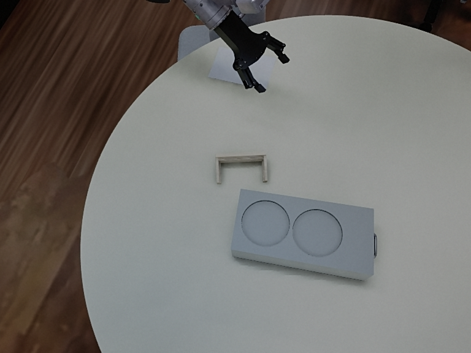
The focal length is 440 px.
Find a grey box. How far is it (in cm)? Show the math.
Pixel: (333, 227)
Edge pixels: (234, 222), (377, 246)
Apparent size = √((377 - 234)² + (246 - 222)²) = 145 px
Physical size ≈ 25.4 cm
Depth = focal length × physical size / apparent size = 440 × 25.4 / 145 = 77.1 cm
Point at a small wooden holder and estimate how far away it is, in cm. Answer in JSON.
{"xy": [263, 159], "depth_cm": 89.6}
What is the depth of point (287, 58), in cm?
83.6
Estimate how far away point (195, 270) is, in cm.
85.5
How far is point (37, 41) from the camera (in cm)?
211.6
